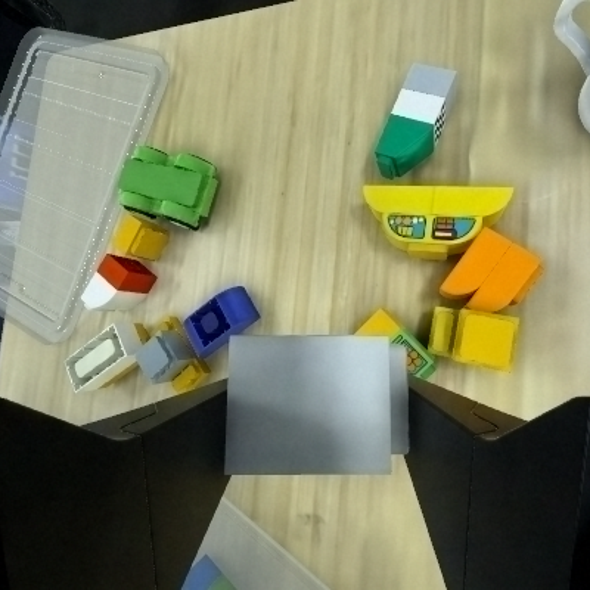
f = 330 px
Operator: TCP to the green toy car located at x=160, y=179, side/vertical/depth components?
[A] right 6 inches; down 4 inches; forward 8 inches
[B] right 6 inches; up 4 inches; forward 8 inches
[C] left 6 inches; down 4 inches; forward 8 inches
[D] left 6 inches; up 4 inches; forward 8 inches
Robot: [D] left 6 inches; up 4 inches; forward 8 inches
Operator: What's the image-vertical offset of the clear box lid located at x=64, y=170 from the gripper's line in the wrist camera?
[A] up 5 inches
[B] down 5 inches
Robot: [A] up 5 inches
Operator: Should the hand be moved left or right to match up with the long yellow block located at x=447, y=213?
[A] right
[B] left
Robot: [A] right
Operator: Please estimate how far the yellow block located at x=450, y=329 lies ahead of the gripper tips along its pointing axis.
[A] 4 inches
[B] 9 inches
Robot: [A] 4 inches
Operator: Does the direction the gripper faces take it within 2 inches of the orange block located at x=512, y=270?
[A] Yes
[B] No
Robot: [B] No
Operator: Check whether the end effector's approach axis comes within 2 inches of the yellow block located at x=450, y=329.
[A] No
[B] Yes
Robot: [A] No
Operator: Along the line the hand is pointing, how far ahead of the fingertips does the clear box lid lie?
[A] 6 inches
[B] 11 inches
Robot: [B] 11 inches
